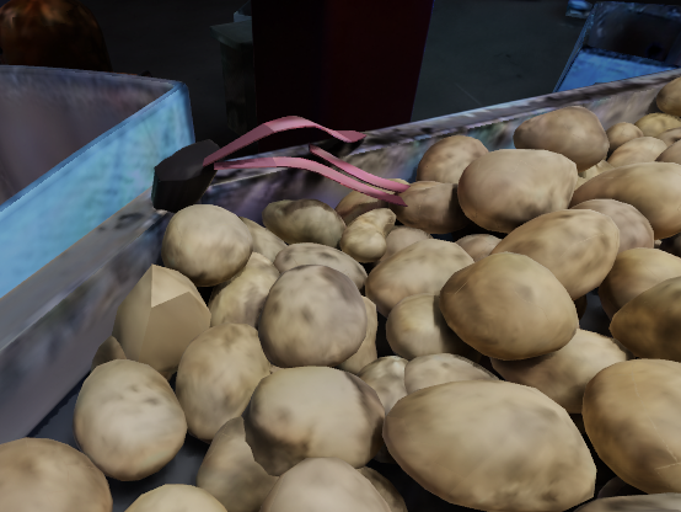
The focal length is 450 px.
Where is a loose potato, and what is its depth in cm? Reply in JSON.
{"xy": [652, 417], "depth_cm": 12.9}
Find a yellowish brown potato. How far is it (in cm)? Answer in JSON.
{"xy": [505, 289], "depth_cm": 16.1}
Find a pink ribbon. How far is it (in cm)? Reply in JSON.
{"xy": [352, 137], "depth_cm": 28.3}
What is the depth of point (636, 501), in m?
0.126
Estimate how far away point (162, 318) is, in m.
0.186
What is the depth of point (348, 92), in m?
0.433
